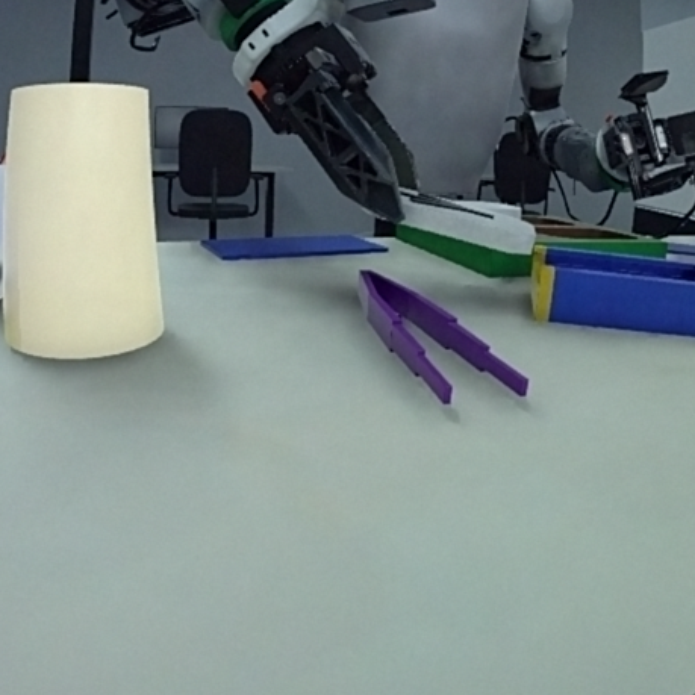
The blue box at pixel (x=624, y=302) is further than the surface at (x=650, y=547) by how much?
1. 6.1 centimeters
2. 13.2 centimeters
2
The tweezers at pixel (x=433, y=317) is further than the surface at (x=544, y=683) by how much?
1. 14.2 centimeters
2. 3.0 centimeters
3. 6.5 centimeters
1
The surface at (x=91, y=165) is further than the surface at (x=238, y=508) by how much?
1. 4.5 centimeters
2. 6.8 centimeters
1
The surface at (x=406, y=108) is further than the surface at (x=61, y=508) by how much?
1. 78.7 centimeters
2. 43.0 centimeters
2
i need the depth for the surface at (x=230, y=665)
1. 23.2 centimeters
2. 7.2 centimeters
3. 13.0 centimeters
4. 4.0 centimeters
2
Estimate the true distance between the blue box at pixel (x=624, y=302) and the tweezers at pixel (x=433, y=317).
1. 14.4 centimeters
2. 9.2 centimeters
2
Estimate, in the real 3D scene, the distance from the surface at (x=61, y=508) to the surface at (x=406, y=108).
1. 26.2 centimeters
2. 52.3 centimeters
2
